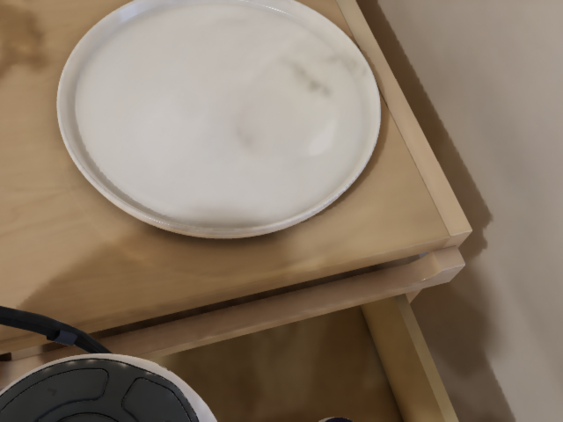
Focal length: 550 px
The straight-line distance between the point at (24,56) and the white plate located at (266,122) is 8.7 inches.
From where the picture was taken, the point at (24,56) is about 19.0 inches away.
Along the camera's viewing axis, the white plate located at (266,122) is 18.2 inches out.
Along the camera's viewing axis, the point at (384,181) is 17.8 inches out.
